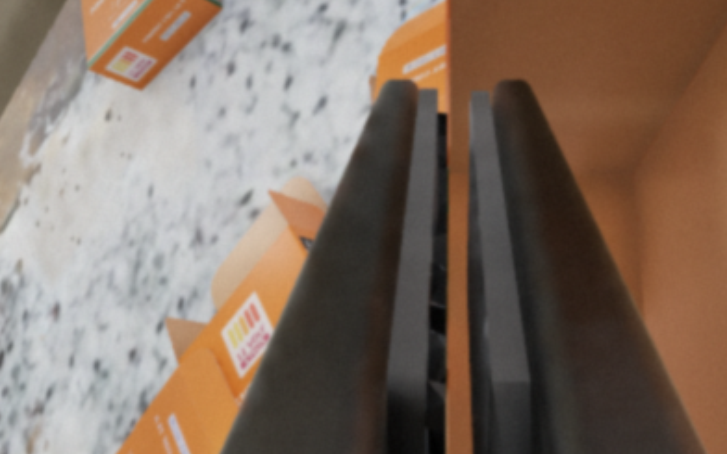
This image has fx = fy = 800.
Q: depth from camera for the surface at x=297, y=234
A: Around 16.2 in.
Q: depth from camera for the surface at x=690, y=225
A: Around 5.7 in.
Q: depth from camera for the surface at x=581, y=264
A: Around 1.9 in.
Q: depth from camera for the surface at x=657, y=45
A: Around 5.2 in.
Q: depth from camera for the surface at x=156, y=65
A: Around 24.8 in.
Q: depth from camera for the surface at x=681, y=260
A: Around 6.0 in.
